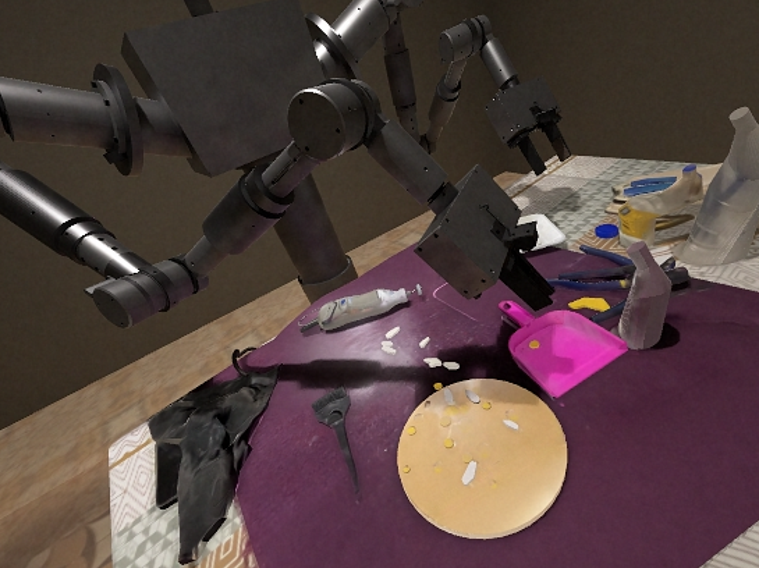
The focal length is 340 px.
the translucent bottle @ (632, 323) vs the tall translucent bottle @ (730, 203) closest = The translucent bottle
the round yellow-orange disc @ (527, 490) width = 205 mm
the yellow label plastic bottle @ (641, 223)/the crumpled black cloth @ (202, 496) farther from lens = The yellow label plastic bottle
